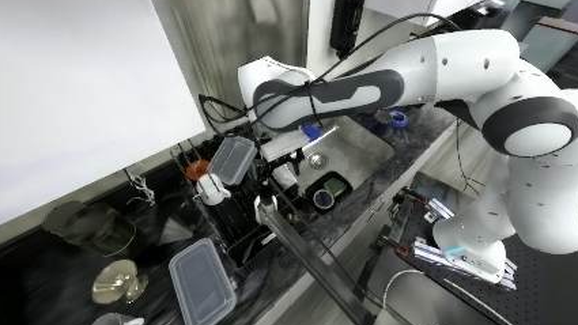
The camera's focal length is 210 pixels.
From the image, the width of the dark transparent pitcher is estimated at 5.1 inches.
